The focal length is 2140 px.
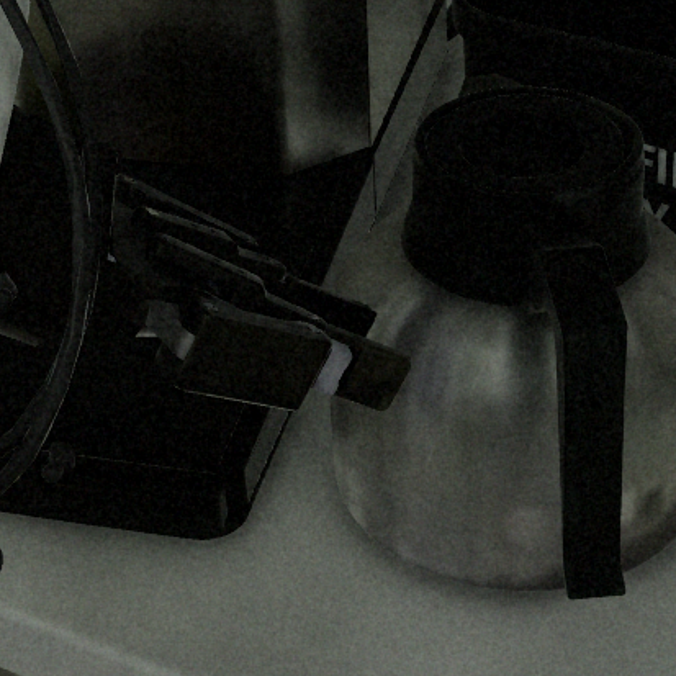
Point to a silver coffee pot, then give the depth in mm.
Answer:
(536,251), 816 mm

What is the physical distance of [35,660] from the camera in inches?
35.99

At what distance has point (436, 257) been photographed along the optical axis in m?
0.865

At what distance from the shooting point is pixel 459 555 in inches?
35.16

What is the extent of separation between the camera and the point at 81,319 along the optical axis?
0.600 metres

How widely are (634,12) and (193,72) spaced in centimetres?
21.9

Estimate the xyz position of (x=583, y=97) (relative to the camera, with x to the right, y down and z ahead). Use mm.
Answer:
(101, -99, 894)

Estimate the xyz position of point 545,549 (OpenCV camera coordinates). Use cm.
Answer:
(8.6, 8.7, 88.2)

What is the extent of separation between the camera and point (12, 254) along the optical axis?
2.235 ft

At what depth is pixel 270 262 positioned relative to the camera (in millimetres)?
778

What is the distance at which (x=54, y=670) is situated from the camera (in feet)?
2.988

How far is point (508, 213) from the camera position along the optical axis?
0.835 metres
